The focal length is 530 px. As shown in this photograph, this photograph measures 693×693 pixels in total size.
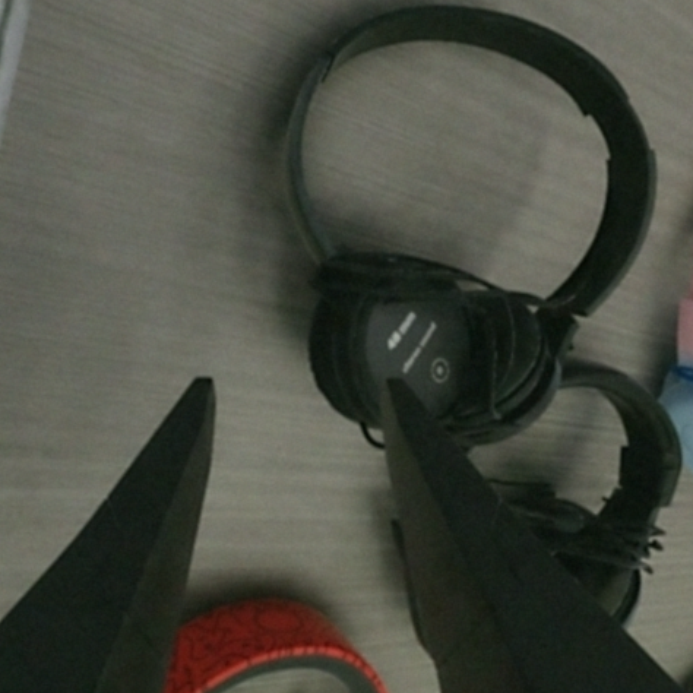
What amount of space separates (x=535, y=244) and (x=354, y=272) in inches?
5.69

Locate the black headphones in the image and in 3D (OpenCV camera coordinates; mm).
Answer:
[417,331], at (26, -8, 212)

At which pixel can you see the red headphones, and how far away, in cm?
(258,635), 26.0 cm

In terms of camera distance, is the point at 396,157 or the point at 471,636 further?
the point at 396,157

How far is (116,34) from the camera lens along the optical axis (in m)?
0.171

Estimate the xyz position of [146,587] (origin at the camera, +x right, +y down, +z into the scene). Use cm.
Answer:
(-3.0, 3.4, 8.1)

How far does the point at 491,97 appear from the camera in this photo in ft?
0.840

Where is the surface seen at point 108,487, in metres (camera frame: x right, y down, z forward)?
(-0.104, 0.059, 0.230)

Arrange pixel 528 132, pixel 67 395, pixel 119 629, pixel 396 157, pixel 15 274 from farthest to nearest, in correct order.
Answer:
pixel 528 132
pixel 396 157
pixel 67 395
pixel 15 274
pixel 119 629

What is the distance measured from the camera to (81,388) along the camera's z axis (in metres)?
0.209

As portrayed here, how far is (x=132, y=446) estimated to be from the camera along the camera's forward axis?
229 millimetres

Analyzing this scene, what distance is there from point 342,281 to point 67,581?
0.464 ft

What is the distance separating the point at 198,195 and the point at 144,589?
0.529 feet

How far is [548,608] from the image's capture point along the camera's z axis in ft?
0.260

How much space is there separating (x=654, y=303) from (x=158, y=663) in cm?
36.3

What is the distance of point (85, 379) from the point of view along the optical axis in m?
0.209

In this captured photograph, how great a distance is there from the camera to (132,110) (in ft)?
0.597

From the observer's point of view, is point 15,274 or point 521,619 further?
point 15,274

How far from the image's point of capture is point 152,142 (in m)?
0.189
